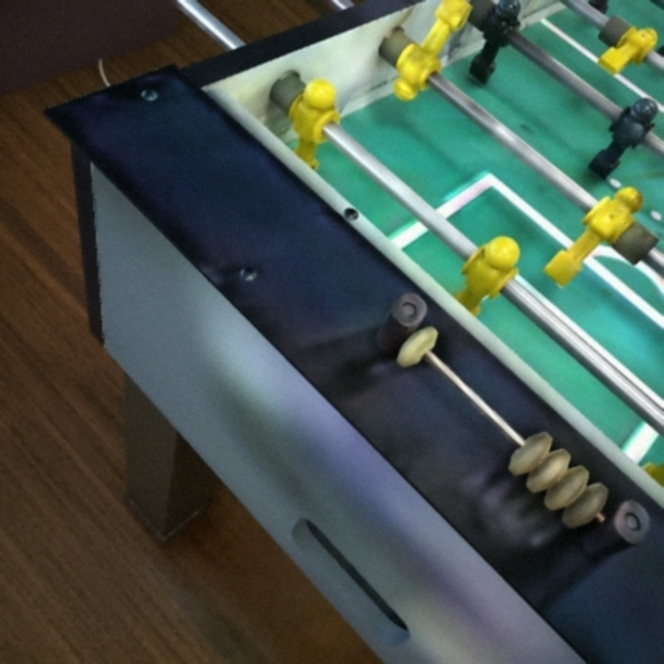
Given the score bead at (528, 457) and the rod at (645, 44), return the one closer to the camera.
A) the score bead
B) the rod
A
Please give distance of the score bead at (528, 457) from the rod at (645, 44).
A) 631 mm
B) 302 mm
A
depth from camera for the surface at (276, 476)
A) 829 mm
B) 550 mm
B
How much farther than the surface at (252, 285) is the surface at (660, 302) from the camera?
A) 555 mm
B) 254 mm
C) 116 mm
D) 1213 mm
B
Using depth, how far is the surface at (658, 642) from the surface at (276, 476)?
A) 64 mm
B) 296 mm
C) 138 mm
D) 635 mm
B
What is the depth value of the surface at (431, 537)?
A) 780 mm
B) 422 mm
B
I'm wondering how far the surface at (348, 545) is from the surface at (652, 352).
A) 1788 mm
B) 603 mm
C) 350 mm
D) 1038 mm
C
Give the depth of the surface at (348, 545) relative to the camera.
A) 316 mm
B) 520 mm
B
